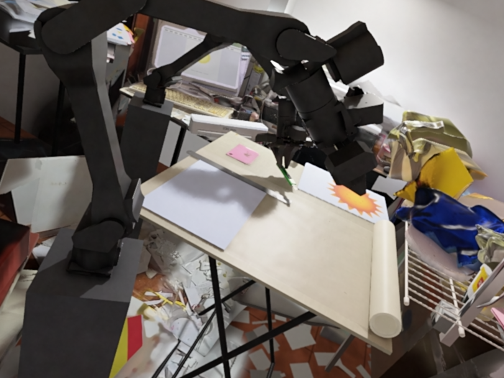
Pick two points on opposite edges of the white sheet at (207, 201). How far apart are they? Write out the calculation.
Real span ~ 21.4 cm
Edge pixels: (168, 180), (245, 221)
Span in the image = sqrt((245 - 168)**2 + (221 - 180)**2) = 87 px
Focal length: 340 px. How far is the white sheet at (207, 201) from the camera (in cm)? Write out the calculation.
Distance from the camera = focal length * real span / span in the image = 340 * 21.4 / 87 = 83.6 cm
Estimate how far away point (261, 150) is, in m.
1.214
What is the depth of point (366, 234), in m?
0.977
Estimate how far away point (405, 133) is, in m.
1.118
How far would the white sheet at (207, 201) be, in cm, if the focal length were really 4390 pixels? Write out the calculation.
Distance from the camera = focal length * real span / span in the image = 4390 * 21.4 / 87 = 1079.8 cm
